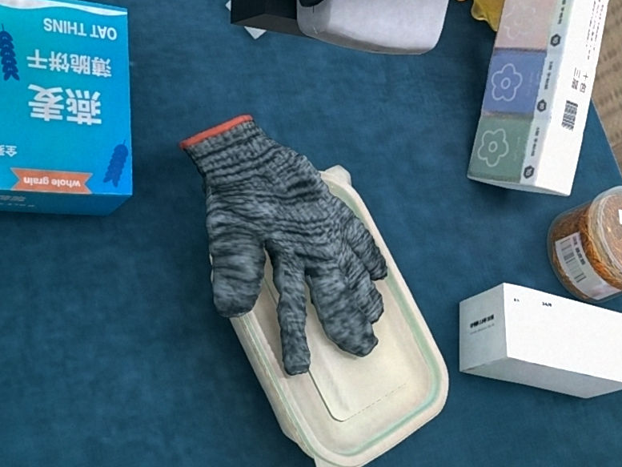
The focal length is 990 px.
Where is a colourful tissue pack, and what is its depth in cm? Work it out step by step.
Pixel: (518, 106)
Opposite edges: (500, 17), (601, 37)
Apparent size = √((601 - 500)² + (37 - 17)²) = 103 px
Physical size ≈ 8.5 cm
Depth = focal length × physical size / apparent size = 990 × 8.5 / 103 = 81.7 cm
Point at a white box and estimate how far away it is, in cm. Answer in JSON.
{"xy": [519, 351], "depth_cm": 71.6}
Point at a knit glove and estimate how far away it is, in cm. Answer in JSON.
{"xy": [249, 207], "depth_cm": 61.9}
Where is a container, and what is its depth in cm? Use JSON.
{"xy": [258, 364], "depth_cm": 62.2}
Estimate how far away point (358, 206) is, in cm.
68.7
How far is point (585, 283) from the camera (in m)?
0.823
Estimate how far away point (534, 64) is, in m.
0.802
